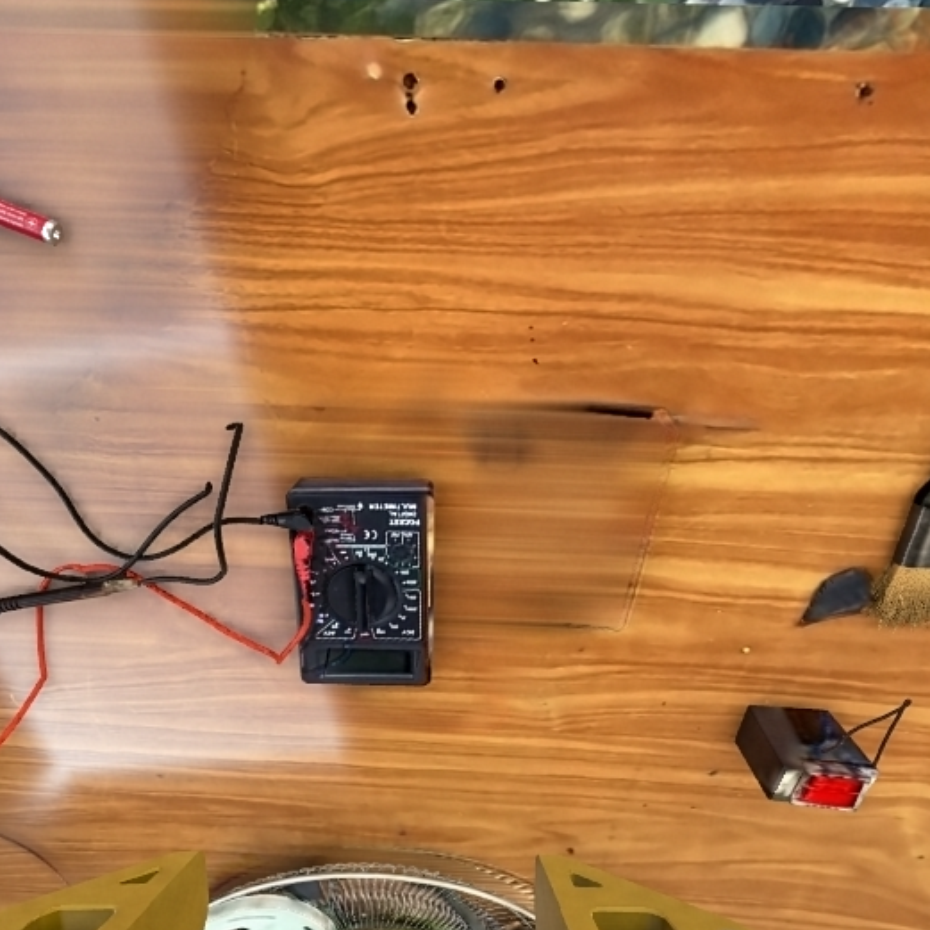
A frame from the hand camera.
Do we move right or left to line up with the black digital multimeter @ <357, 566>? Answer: left
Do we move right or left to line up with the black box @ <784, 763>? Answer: right
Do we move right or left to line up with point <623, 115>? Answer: right
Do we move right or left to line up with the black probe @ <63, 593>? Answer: left
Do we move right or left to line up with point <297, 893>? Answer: left
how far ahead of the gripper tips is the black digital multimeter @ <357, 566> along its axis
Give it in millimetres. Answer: 190 millimetres
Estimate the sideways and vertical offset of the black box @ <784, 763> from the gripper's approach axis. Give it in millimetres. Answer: 212 millimetres right / 109 millimetres down
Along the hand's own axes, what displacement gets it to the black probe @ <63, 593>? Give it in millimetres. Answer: 201 millimetres left / 16 millimetres down / 217 millimetres forward
